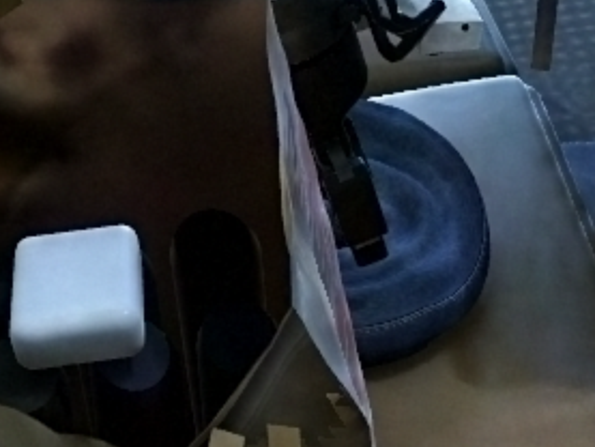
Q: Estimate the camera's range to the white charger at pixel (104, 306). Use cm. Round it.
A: Approx. 64cm
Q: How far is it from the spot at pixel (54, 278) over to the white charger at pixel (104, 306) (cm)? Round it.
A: Approx. 3cm
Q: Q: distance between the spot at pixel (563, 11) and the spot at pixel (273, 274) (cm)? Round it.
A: Approx. 124cm
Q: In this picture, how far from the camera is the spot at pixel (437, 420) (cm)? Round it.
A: Approx. 94cm
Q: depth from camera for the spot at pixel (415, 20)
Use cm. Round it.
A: Approx. 75cm
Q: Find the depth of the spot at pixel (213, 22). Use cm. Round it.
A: Approx. 65cm
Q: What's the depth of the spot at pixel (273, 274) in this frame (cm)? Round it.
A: Approx. 85cm
